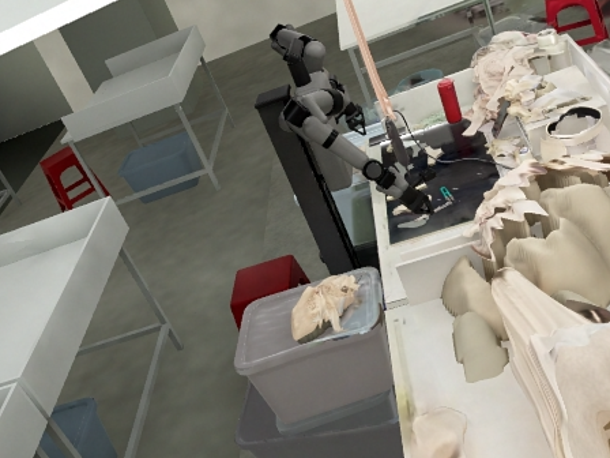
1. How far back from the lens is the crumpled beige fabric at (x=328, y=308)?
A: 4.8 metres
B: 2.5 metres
B
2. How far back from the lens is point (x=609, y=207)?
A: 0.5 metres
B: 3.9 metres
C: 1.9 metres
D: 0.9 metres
C
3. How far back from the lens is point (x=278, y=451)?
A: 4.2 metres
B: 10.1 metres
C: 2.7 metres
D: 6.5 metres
C
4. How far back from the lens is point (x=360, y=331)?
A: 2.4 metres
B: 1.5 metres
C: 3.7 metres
A
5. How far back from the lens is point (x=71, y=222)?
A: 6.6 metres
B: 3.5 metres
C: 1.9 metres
B
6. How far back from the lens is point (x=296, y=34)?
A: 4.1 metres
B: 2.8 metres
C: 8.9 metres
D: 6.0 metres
B
